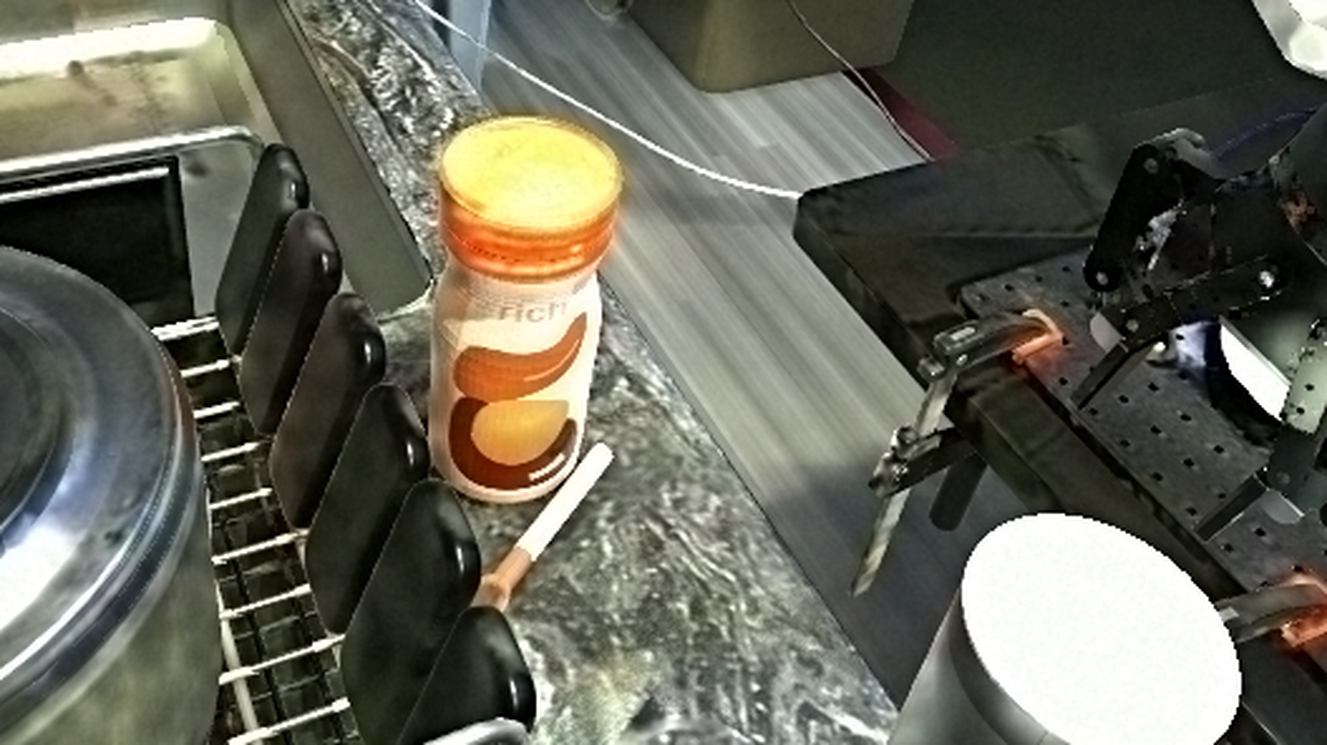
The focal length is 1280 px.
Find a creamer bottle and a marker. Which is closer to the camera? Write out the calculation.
Creamer bottle: pixel (497, 391), depth ≈ 53.5 cm
Marker: pixel (592, 469), depth ≈ 59.6 cm
Depths: 53.5 < 59.6
Closer to the camera: creamer bottle
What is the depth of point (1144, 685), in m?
0.350
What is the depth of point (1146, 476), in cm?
71.3
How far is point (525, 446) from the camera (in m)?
0.559
